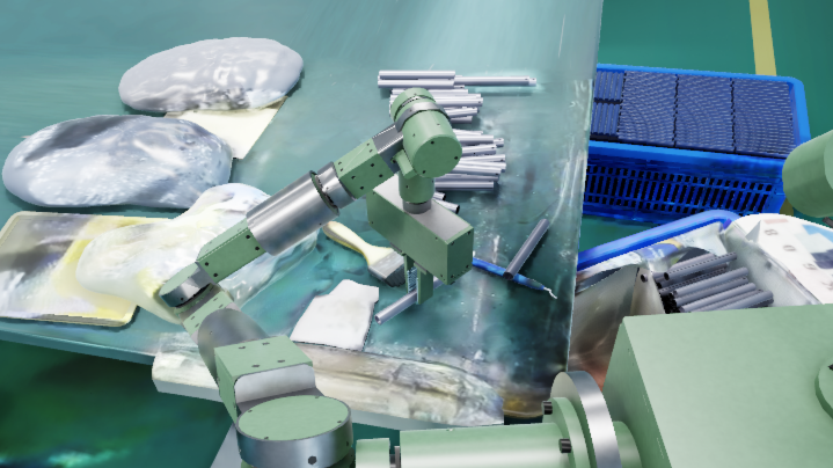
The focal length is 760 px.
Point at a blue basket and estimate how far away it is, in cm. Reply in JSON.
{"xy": [628, 245], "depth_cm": 136.6}
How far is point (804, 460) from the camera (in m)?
0.447
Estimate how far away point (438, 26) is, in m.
1.586
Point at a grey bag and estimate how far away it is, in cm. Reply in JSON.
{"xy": [147, 175], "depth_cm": 124.1}
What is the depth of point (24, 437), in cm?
197.2
